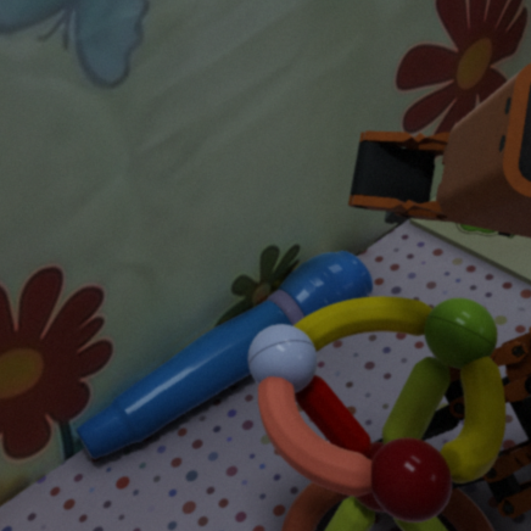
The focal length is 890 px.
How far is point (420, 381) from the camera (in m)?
0.451
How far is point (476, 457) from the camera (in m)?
0.389
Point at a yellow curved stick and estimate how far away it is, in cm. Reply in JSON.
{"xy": [473, 447], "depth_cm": 39.1}
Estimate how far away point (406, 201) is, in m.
0.361
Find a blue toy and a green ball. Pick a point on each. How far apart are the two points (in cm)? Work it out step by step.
Blue toy: at (205, 376), depth: about 62.4 cm
Green ball: at (471, 334), depth: about 43.1 cm
Difference in the image plane: about 13.8 cm
Depth difference = 62.4 - 43.1 = 19.3 cm
Distance = sqrt(difference in the image plane^2 + depth difference^2) = sqrt(13.8^2 + 19.3^2) = 23.7 cm
